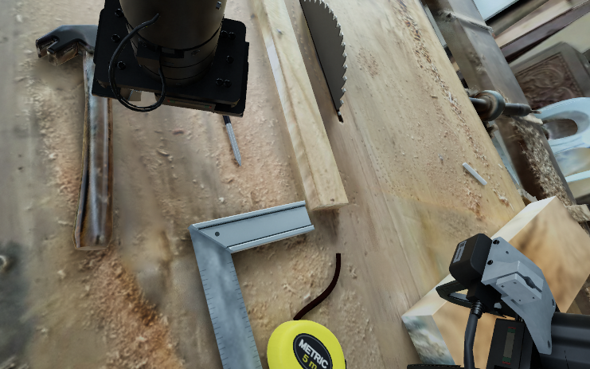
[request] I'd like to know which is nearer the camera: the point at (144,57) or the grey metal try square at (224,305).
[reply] point at (144,57)
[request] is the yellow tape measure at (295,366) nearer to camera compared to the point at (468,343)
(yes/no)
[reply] no
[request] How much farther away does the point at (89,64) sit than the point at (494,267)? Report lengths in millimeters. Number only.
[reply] 89
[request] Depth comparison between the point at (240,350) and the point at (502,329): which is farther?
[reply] point at (240,350)
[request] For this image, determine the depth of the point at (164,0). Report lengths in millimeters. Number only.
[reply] 128
